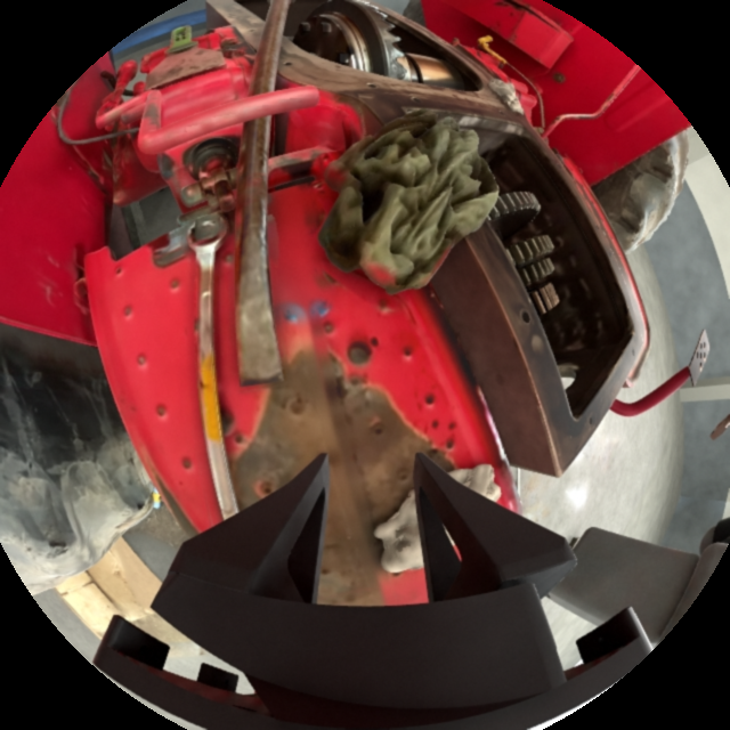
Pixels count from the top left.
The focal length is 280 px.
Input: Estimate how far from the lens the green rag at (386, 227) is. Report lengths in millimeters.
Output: 155mm
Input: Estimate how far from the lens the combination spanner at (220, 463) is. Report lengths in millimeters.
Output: 159mm
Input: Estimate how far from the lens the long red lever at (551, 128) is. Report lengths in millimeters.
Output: 250mm
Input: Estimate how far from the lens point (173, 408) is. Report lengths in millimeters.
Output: 162mm
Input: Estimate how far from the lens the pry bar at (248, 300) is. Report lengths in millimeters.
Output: 163mm
